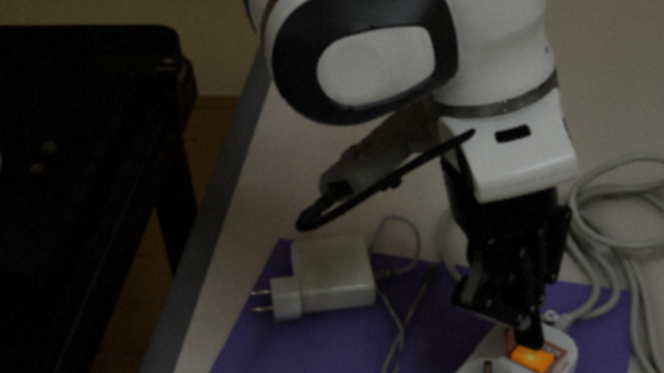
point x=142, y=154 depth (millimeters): 1068
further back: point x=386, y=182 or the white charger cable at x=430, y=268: white charger cable at x=430, y=268
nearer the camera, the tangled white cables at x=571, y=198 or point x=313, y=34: point x=313, y=34
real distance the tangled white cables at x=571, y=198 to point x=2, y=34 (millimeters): 682
